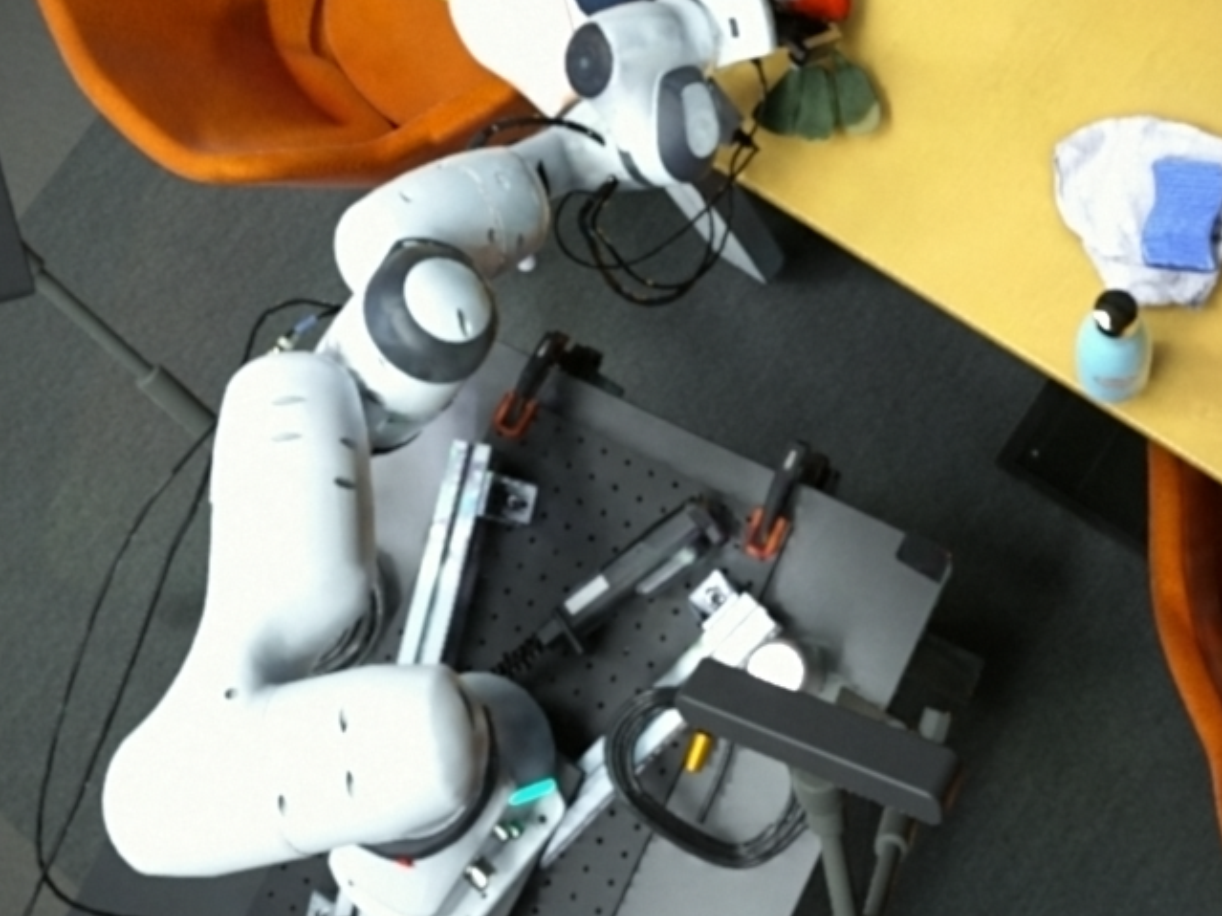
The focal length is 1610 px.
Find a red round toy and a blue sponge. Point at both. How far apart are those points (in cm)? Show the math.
Red round toy: pixel (800, 106), depth ≈ 170.1 cm
Blue sponge: pixel (1177, 188), depth ≈ 158.8 cm
Offset in the image plane ≈ 38.0 cm
Depth offset = 170.1 - 158.8 = 11.3 cm
Total distance = √(offset in the image plane² + depth offset²) = √(38.0² + 11.3²) = 39.6 cm
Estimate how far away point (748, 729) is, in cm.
94.9
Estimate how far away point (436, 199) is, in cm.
129.7
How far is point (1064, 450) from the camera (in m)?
2.319
